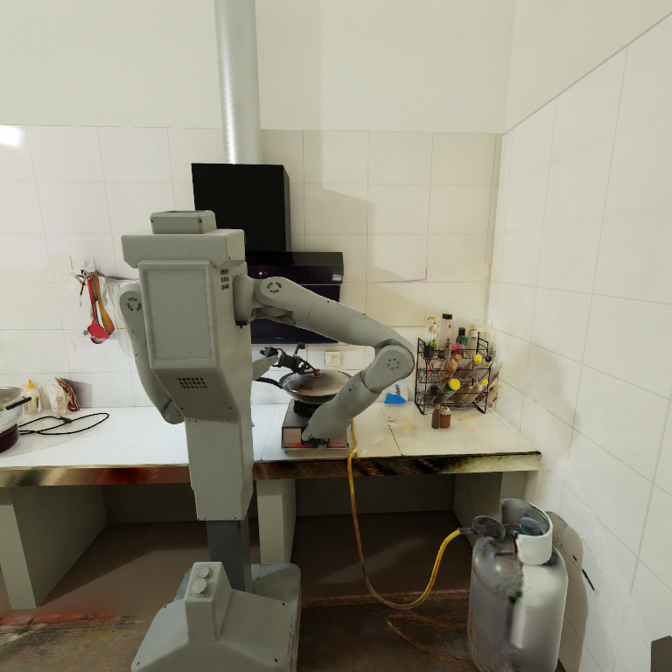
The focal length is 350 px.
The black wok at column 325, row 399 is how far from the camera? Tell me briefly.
1.53 m.
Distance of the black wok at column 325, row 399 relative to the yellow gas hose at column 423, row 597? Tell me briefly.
About 0.87 m.
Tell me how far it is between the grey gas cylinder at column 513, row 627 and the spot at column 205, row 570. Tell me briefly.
1.07 m
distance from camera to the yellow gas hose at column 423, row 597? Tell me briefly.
Somewhere near 1.38 m.
